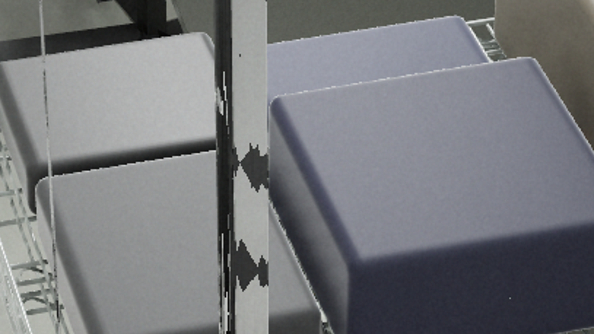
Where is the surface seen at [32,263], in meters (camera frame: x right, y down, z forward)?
(-0.241, 0.088, 2.701)

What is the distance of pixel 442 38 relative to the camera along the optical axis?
2923 millimetres

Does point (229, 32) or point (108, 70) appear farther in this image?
point (108, 70)

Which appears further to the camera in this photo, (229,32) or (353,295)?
(353,295)

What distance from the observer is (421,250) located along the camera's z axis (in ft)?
8.258

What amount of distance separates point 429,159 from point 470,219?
0.305 feet

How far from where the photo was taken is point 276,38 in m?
4.477

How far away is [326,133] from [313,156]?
0.124 feet

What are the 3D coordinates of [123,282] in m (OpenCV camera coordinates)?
(-0.150, 0.099, 2.558)

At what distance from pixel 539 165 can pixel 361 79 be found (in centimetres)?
30.3

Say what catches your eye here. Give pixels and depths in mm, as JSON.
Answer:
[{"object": "navy bin", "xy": [513, 197], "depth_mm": 2577}]

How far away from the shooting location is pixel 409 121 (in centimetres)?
266.9

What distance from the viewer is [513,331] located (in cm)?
258.9

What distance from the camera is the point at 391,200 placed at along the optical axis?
8.440ft

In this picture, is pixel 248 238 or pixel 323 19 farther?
pixel 323 19

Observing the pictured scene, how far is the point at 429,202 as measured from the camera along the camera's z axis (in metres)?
2.571

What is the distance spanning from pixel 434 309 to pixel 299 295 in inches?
4.56

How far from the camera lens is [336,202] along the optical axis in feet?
8.432
